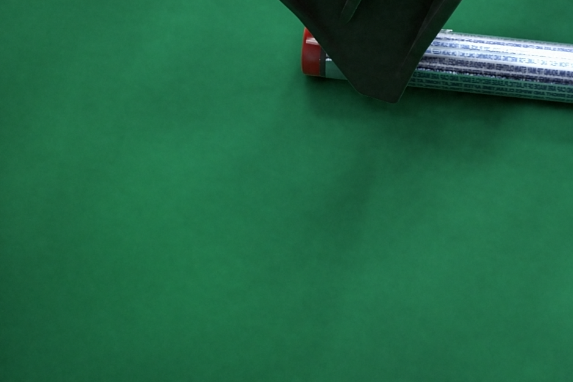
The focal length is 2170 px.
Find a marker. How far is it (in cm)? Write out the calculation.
Location: (507, 69)
Opposite edges: (513, 97), (519, 38)
Span in the image = √((519 - 513)² + (97 - 38)²) = 59 px
True span ≈ 1.7 cm
Distance from the camera = focal length · true span / span in the image = 2170 · 1.7 / 59 = 62.5 cm
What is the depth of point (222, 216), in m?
0.604
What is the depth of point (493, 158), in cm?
62.2
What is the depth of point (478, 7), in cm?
66.2
